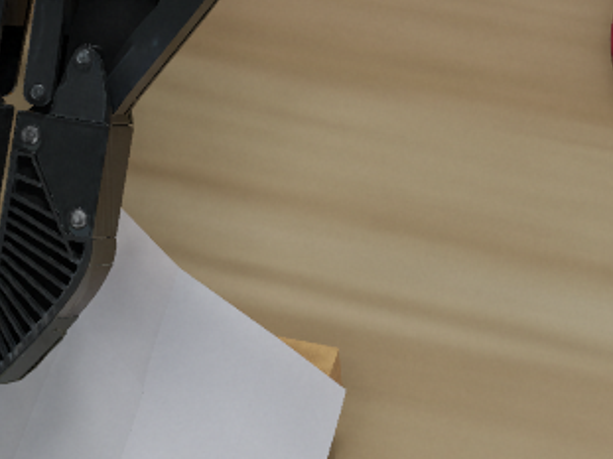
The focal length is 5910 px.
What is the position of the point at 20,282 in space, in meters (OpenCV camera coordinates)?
(-0.072, 0.013, 1.483)

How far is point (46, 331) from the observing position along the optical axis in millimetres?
1482

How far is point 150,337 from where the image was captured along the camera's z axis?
1.591 meters

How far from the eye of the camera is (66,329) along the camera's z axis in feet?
4.918

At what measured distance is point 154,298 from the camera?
62.81 inches

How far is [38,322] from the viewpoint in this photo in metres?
1.479

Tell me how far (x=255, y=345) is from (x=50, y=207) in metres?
0.155

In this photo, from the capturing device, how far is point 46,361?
154.5 centimetres

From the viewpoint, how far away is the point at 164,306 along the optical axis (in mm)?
1599

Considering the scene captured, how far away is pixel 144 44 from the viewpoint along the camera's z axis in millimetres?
1477

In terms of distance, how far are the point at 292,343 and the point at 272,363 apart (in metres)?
0.027

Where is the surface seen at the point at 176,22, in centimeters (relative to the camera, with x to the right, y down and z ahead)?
(-3.2, -5.2, 147.5)

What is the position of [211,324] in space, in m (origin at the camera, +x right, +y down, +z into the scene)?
(-0.026, 0.026, 1.612)

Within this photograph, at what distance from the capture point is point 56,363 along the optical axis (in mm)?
1549
